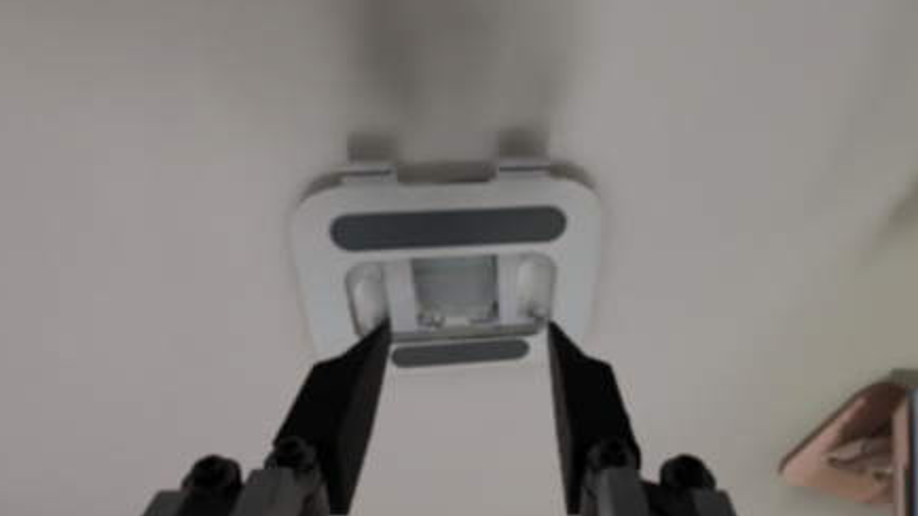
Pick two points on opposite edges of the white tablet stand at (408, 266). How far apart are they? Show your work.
True span ≈ 15.2 cm
Opposite edges: (298, 269), (598, 261)
Span in the image = √((598 − 298)² + (269 − 261)²) = 300 px
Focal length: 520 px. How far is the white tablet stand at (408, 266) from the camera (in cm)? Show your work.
Depth = focal length × true span / span in the image = 520 × 15.2 / 300 = 26.3 cm
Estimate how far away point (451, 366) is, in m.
0.299
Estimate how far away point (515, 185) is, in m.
0.243
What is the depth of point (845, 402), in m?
0.384
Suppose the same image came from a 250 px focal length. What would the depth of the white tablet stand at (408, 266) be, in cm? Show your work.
Depth = focal length × true span / span in the image = 250 × 15.2 / 300 = 12.7 cm
